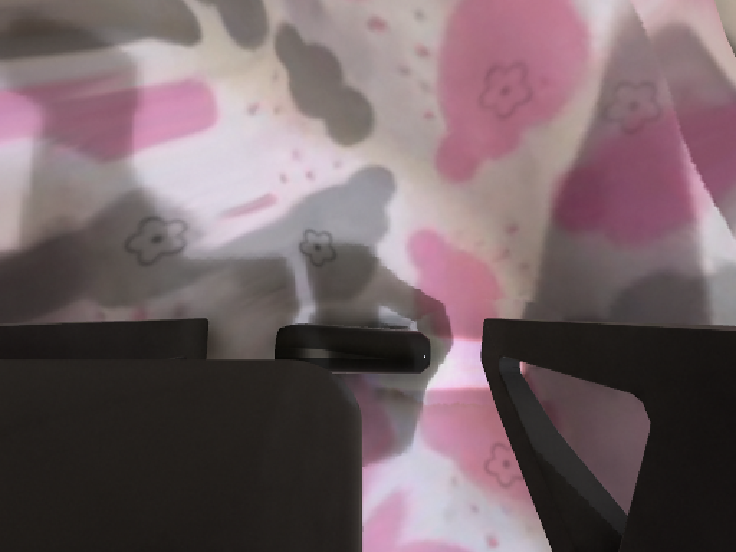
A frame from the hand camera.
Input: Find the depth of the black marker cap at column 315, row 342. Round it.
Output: That's 11 centimeters.
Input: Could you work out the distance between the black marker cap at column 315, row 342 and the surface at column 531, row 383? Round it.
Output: 8 centimeters or so.
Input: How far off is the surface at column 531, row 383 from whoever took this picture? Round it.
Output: Around 12 centimeters.
